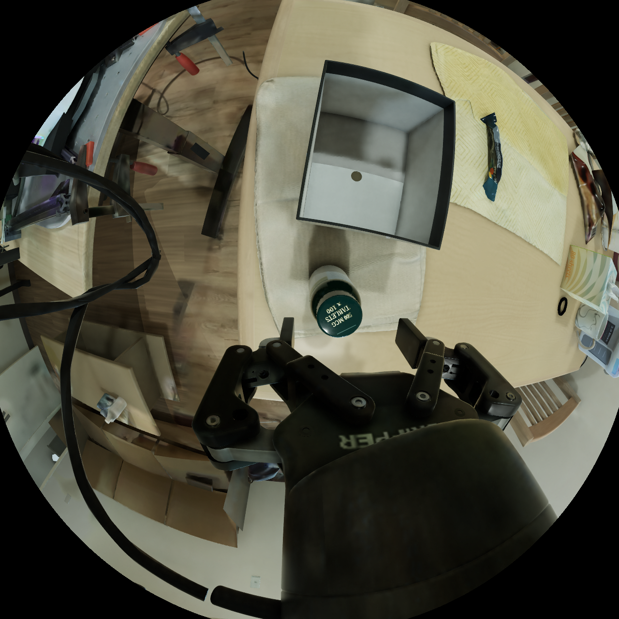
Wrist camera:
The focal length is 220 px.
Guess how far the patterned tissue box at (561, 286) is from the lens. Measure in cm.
Looks like 28.3 centimeters.
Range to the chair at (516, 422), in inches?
Roughly 17.8 inches from the viewpoint.
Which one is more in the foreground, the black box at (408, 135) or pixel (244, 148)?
The black box at (408, 135) is closest.
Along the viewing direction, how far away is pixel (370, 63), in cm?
I'd estimate 16.6 centimeters.
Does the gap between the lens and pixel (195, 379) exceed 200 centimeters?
No
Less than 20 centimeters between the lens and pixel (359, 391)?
Yes
